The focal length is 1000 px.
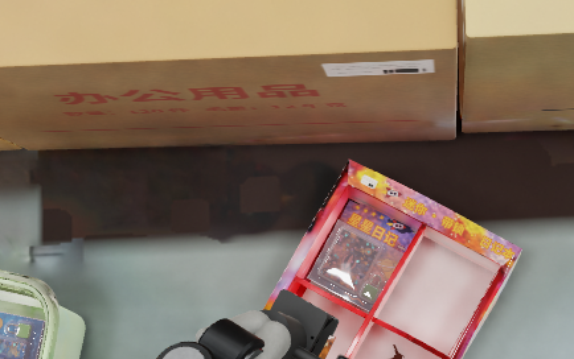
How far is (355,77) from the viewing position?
0.99 metres

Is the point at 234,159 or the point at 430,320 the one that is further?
the point at 234,159

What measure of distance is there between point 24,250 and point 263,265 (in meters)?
0.34

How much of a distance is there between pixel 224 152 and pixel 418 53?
0.49m

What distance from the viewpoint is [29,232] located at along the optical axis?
1.38m

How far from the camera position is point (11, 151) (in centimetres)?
140.7

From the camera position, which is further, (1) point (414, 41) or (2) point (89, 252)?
(2) point (89, 252)

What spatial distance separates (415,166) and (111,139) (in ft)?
1.31

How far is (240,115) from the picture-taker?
1166 mm

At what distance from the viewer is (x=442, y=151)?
1.30 m

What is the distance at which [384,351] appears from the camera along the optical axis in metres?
1.27

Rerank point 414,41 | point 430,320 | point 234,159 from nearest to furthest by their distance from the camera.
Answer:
point 414,41, point 430,320, point 234,159

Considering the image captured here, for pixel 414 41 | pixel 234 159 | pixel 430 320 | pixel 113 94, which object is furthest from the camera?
pixel 234 159

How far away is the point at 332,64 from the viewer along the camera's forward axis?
945mm

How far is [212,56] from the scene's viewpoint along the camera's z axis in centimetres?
93.1

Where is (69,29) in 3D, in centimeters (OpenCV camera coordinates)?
(-20.9, -14.4, 95.8)

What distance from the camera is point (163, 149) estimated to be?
1.37m

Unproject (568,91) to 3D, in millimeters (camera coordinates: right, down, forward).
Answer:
(300, -94, 1076)

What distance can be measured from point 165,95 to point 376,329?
0.42 m

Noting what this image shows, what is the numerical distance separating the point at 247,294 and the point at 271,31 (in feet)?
1.60

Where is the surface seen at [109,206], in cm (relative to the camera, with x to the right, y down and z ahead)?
(-24.4, 3.7, 136.9)

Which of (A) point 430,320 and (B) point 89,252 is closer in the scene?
(A) point 430,320

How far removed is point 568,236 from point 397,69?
16.69 inches
